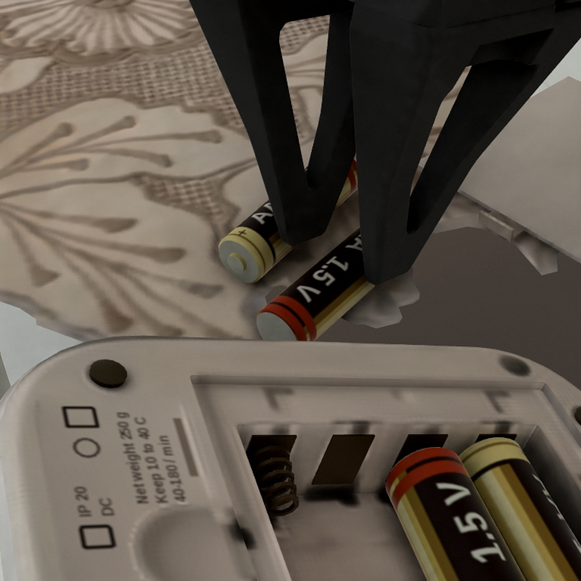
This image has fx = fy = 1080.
Question: In this image, which is closer: the surface at <135, 202> or the surface at <370, 344>?
Answer: Pretty sure it's the surface at <370, 344>.

Question: Of the surface at <80, 73> and the surface at <52, 426>, which is a longer way from the camera?
Answer: The surface at <80, 73>.

Question: How far away does the surface at <121, 505> sit from the point where this was shot?
Answer: 5.9 inches, roughly.

Question: Is the surface at <450, 408> less than 19 inches from the camera?
Answer: yes

